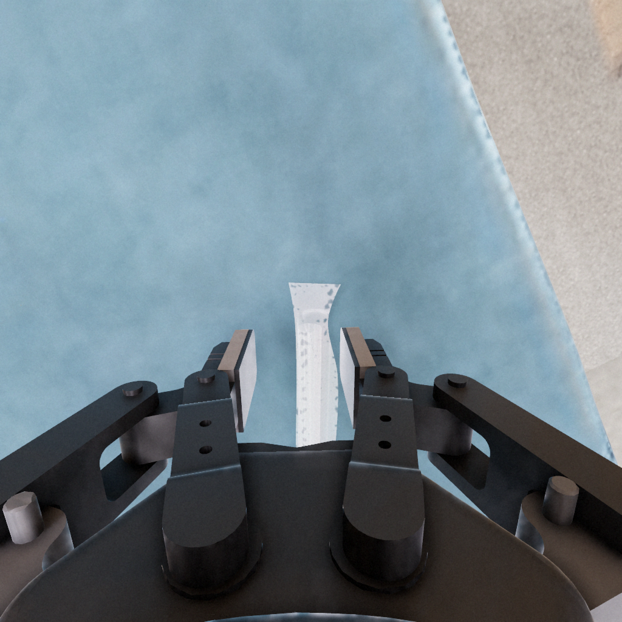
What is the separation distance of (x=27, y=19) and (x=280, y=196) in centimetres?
11.3

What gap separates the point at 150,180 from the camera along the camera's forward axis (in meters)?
0.17

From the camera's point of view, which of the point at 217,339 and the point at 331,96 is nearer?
the point at 331,96

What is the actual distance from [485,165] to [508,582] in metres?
0.16

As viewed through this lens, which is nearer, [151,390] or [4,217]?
[151,390]

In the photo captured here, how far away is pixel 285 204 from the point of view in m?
0.18

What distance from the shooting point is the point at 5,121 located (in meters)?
0.17

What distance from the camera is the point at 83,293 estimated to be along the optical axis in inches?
7.46

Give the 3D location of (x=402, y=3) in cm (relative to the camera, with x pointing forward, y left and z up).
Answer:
(15.5, -3.5, 11.7)

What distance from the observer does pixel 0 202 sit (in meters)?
0.17

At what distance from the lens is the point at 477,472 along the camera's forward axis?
4.19 inches

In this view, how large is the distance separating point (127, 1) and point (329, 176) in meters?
0.10

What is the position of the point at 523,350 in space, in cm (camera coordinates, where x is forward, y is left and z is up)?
(20.6, -10.7, -2.0)

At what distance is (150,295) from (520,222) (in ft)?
0.56

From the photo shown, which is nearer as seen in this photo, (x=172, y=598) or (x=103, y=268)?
(x=172, y=598)

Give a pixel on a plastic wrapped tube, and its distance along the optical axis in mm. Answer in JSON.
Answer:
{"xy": [311, 362], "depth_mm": 192}

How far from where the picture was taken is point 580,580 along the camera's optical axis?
2.57 inches

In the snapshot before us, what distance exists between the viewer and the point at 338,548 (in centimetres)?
6.3
